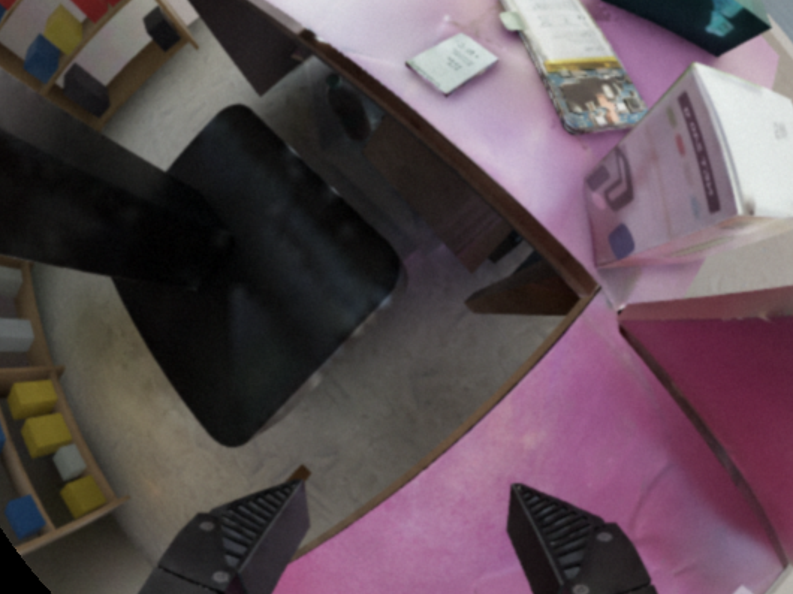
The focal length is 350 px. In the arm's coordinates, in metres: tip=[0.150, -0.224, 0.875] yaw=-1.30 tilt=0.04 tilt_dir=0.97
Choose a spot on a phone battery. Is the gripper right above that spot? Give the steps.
Phone battery: pixel (446, 72)
Spot straight below the gripper: (428, 344)
Error right in the image ≈ 0.022 m
Error up in the image ≈ 0.241 m
Image right, in the arm's axes = (cos(yaw), sin(yaw)) = (cos(-1.30), sin(-1.30)) = (0.267, -0.964)
Image up, in the arm's axes = (-sin(yaw), cos(yaw)) = (0.964, 0.267)
Move = error right × image right + error up × image up = 0.022 × (0.267, -0.964) + 0.241 × (0.964, 0.267) = (0.238, 0.043) m
New position = tip + move = (0.150, -0.224) + (0.238, 0.043) = (0.388, -0.181) m
Length of the move = √(0.238² + 0.043²) = 0.242 m
Lined up (within 0.02 m)? 0.242 ≥ 0.02, so no
